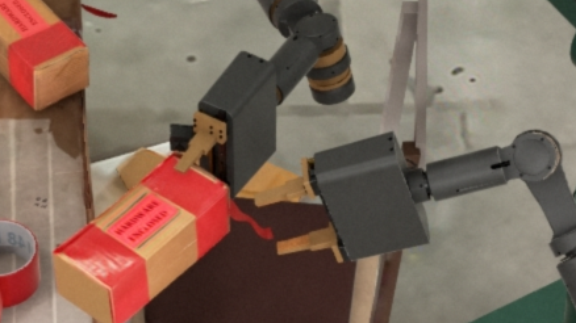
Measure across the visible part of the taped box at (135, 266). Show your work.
Real size ~ 20.2 cm
Opposite edges: (82, 310), (230, 189)
Size in the image = sqrt((230 - 82)**2 + (310 - 189)**2) = 191 px
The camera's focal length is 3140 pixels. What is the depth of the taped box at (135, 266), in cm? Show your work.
Distance = focal length * real size / size in the image = 3140 * 20.2 / 191 = 332.1 cm
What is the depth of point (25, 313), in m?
3.588
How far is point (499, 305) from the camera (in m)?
4.653
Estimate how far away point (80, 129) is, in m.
3.787
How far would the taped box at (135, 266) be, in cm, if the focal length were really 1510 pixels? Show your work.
Distance = focal length * real size / size in the image = 1510 * 20.2 / 191 = 159.7 cm
